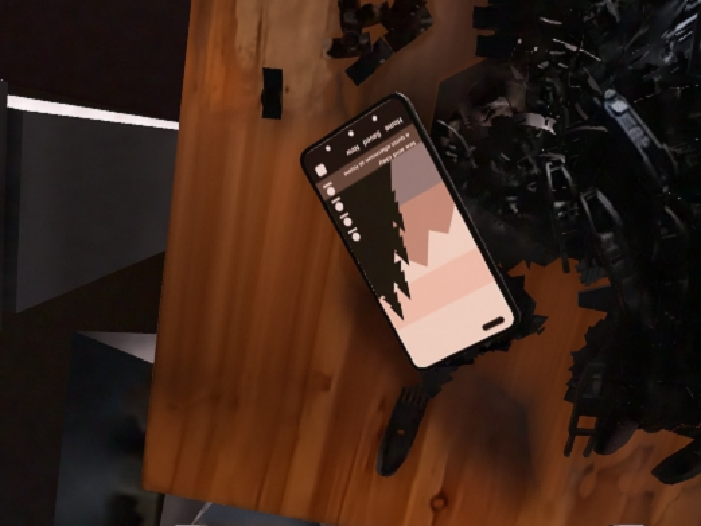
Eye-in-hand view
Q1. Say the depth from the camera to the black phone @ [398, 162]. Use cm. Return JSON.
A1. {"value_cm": 31.3}

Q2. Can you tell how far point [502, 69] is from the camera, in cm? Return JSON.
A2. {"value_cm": 30.9}

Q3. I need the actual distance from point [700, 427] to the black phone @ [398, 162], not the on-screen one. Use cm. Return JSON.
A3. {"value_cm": 29.0}

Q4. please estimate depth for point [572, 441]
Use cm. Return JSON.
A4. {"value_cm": 35.0}

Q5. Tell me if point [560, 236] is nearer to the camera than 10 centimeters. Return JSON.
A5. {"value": false}

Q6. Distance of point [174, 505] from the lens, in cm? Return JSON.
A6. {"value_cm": 74.2}

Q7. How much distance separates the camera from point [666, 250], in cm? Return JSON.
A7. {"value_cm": 28.4}

